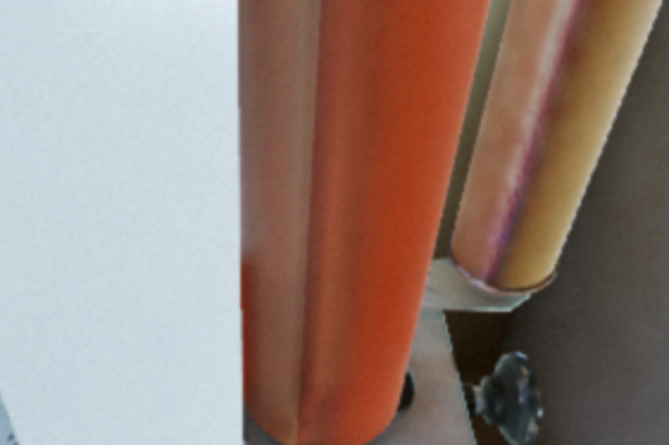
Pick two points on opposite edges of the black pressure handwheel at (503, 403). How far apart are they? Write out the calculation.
Physical span: about 6.2 cm
Opposite edges: (496, 366), (511, 442)
Apparent span = sqrt((511 - 496)^2 + (442 - 366)^2) = 77 px
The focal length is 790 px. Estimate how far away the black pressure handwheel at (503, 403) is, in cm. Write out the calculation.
Distance = focal length * physical span / apparent span = 790 * 6.2 / 77 = 63.6 cm
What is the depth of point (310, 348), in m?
0.482
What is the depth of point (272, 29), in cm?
33.5
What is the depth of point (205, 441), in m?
0.222
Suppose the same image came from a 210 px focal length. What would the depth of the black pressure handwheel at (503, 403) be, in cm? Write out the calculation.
Distance = focal length * physical span / apparent span = 210 * 6.2 / 77 = 16.9 cm
